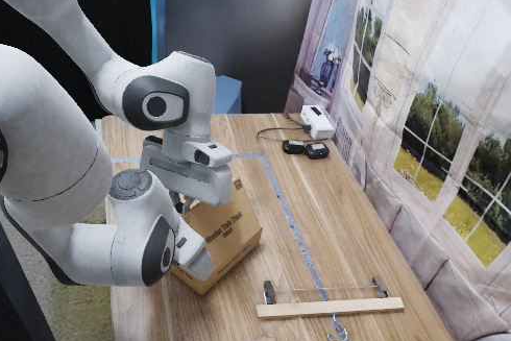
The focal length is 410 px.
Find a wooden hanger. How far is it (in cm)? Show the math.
Location: (313, 308)
Opposite edges: (256, 313), (403, 307)
Size in the image = sqrt((403 - 256)**2 + (313 - 307)**2) = 147 px
Actual size ~ 35.2 cm
Depth = focal length * actual size / size in the image = 410 * 35.2 / 147 = 98.2 cm
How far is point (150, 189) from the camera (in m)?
0.60
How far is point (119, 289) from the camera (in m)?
0.88
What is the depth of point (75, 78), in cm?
226.1
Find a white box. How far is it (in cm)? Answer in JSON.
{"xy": [317, 123], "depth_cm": 135.2}
